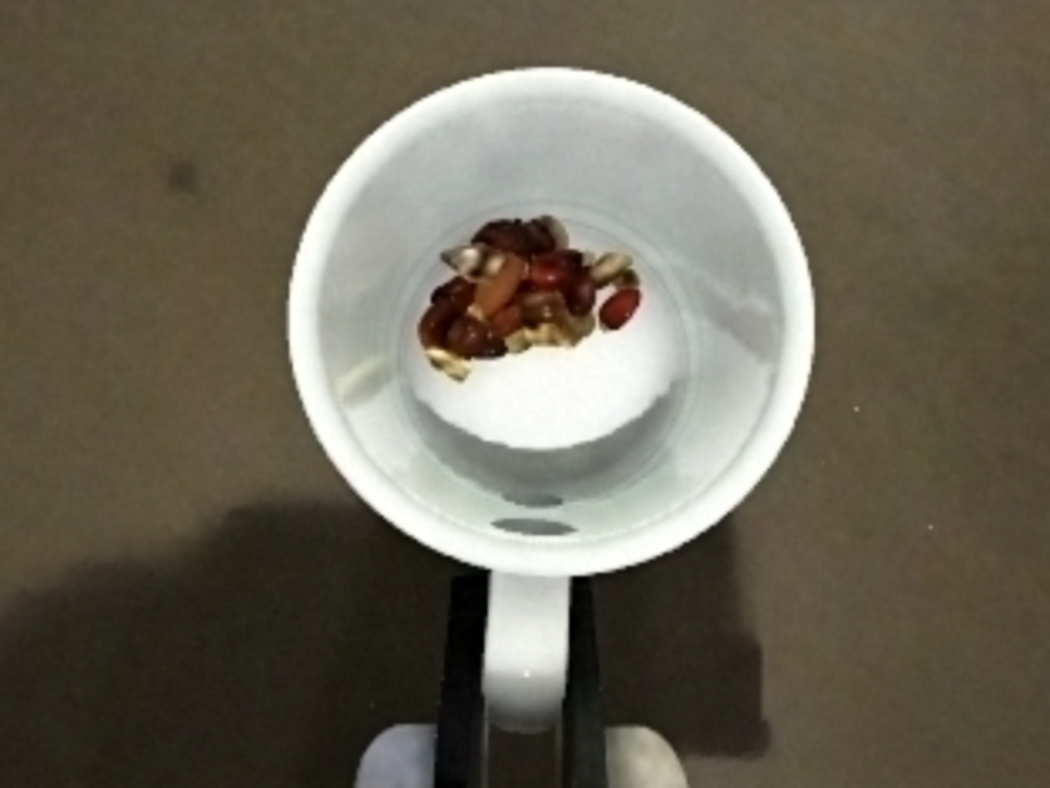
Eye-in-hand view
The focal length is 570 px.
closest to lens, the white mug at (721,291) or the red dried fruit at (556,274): the white mug
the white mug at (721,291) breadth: 8.6 centimetres
